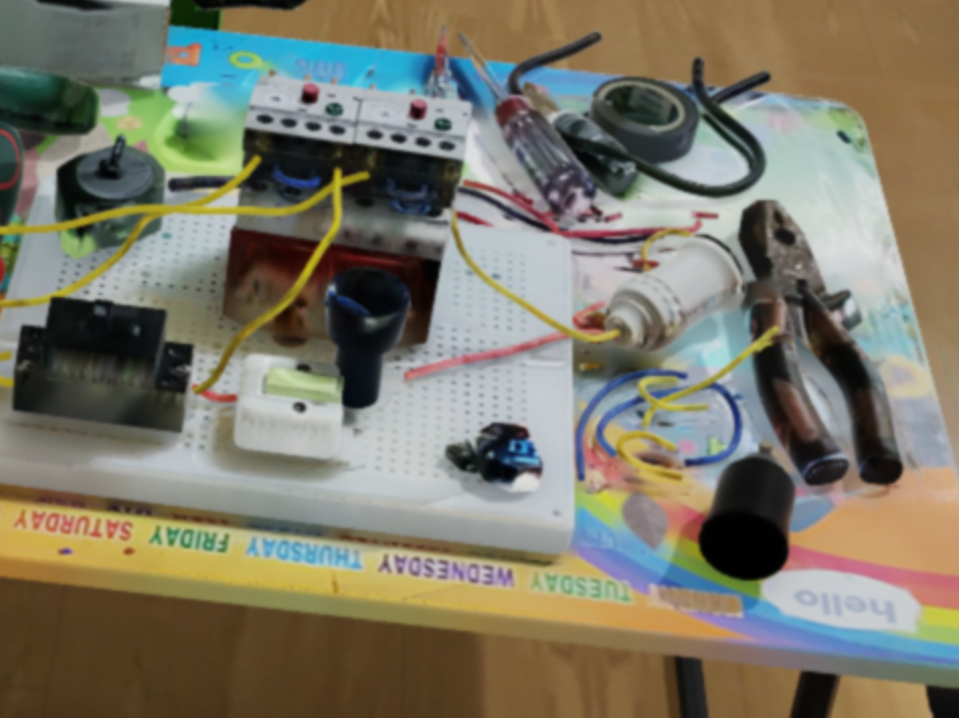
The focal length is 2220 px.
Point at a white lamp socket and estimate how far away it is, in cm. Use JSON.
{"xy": [699, 272], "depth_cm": 97.6}
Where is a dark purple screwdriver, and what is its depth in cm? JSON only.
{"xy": [565, 193], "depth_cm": 103.9}
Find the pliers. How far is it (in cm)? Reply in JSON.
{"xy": [783, 288], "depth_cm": 100.6}
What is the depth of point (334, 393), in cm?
87.1
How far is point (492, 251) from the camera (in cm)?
100.0
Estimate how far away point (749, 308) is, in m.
0.99
